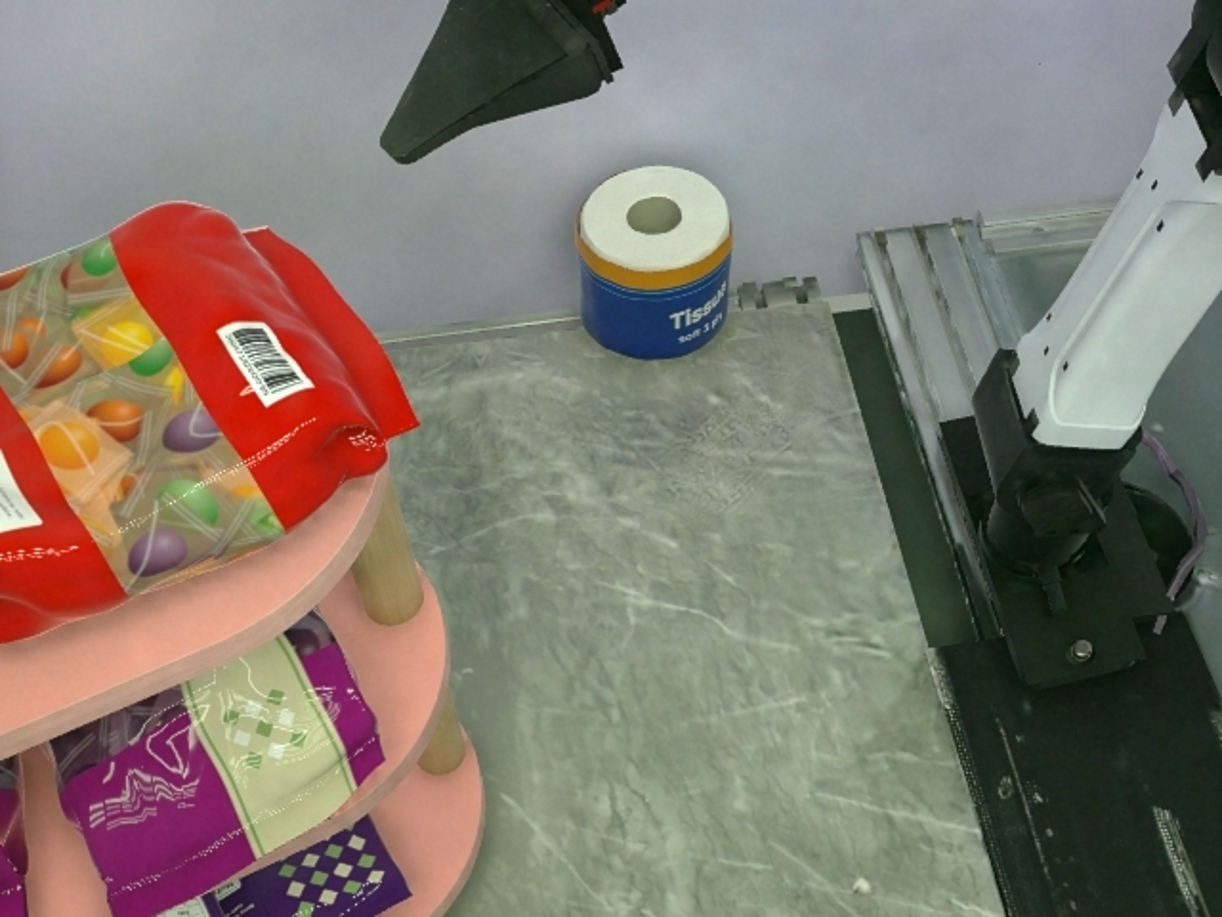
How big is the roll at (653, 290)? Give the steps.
Real span ≈ 13.4 cm
Edge pixels: (653, 166), (653, 361)
Span in the image = 361 - 166 = 195 px
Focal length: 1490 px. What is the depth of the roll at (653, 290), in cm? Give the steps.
Distance from the camera = focal length * real span / span in the image = 1490 * 13.4 / 195 = 102.4 cm
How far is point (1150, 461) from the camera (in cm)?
98.1
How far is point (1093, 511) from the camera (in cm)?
82.6
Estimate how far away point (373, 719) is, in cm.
63.4
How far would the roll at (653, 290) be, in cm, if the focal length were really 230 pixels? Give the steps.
Distance from the camera = focal length * real span / span in the image = 230 * 13.4 / 195 = 15.8 cm
